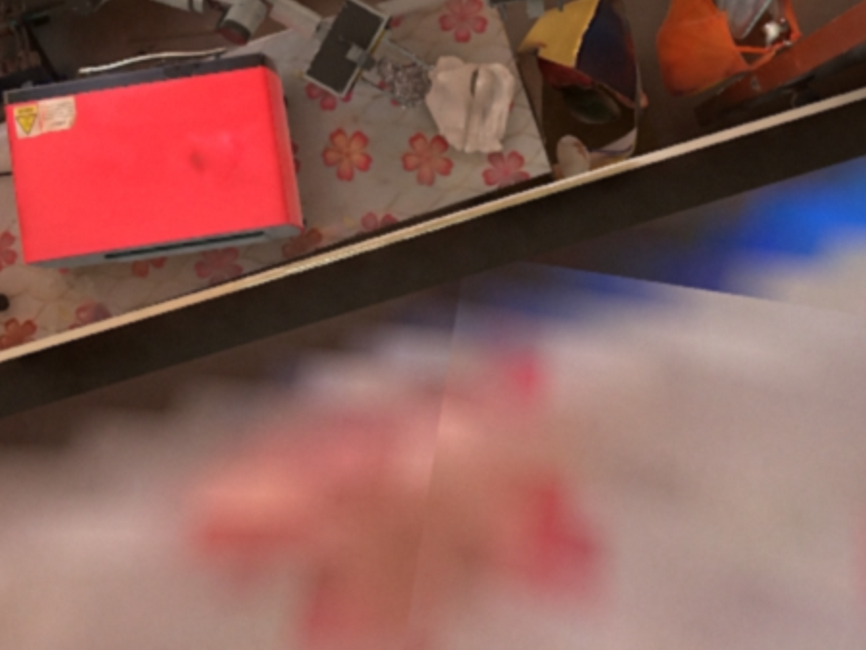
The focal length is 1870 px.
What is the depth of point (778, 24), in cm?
329.4
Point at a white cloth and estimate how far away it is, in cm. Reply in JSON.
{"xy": [485, 112], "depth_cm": 344.6}
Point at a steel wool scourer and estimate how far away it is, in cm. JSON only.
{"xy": [400, 78], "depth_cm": 314.7}
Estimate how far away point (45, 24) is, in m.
4.247
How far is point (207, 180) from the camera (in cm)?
316.8
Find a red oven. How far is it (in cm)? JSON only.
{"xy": [193, 134], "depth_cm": 317.7}
